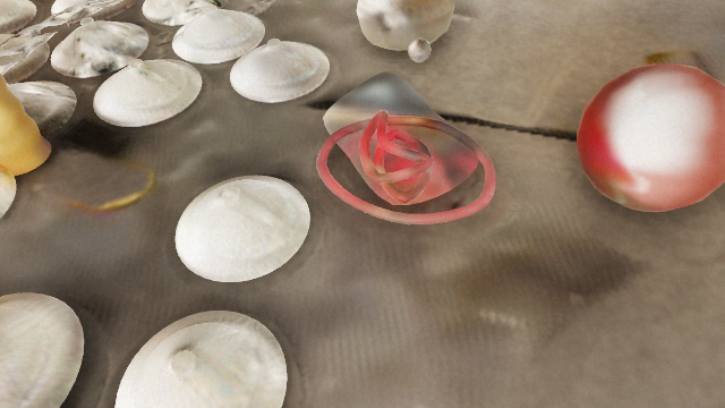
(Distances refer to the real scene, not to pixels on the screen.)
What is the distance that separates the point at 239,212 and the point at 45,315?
0.127 ft

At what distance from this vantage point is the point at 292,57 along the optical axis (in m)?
0.140

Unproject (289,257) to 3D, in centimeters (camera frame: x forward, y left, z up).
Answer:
(10.3, 1.5, -1.1)

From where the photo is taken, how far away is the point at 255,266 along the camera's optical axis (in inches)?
3.97

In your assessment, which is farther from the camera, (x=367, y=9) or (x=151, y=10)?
(x=151, y=10)

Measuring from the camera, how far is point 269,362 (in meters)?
0.087

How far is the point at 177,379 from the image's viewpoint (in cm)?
8.0

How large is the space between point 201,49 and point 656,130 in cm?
12.1

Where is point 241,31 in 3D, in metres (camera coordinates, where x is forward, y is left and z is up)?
(0.155, 0.036, 0.052)

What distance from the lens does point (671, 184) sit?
9.1 cm

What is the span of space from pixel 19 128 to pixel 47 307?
5.0 centimetres

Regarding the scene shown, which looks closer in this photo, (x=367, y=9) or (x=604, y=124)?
(x=604, y=124)

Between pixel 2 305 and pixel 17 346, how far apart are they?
1.4 cm

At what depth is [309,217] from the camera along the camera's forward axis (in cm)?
11.0

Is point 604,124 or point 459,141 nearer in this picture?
point 604,124

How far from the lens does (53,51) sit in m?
0.158

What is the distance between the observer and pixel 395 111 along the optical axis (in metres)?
0.129
